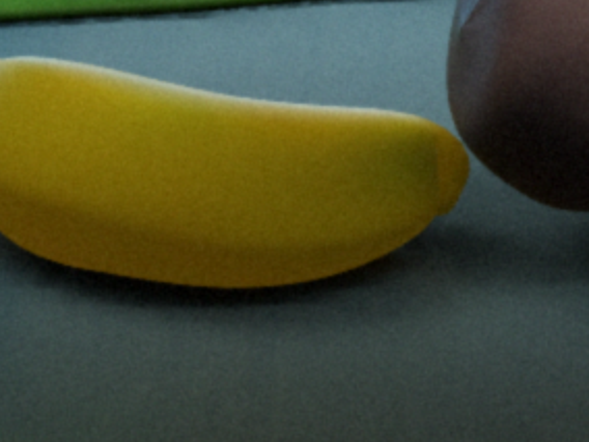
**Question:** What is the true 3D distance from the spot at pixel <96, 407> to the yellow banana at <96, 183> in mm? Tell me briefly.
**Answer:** Just about 29 millimetres.

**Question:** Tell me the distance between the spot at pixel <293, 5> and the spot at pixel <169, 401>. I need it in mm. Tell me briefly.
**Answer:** 108 millimetres

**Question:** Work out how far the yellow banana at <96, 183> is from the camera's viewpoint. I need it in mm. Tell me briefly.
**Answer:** 410 millimetres, roughly.

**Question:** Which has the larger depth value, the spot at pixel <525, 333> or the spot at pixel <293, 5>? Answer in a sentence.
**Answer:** The farther one is the spot at pixel <293, 5>.

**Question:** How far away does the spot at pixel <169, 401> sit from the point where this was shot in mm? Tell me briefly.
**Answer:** 394 millimetres or so.

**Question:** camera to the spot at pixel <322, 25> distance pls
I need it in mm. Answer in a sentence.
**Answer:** I'd estimate 484 millimetres.

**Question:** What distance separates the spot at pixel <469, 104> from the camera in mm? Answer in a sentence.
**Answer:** I'd estimate 406 millimetres.

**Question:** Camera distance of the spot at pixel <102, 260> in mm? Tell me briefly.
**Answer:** Depth: 416 millimetres.

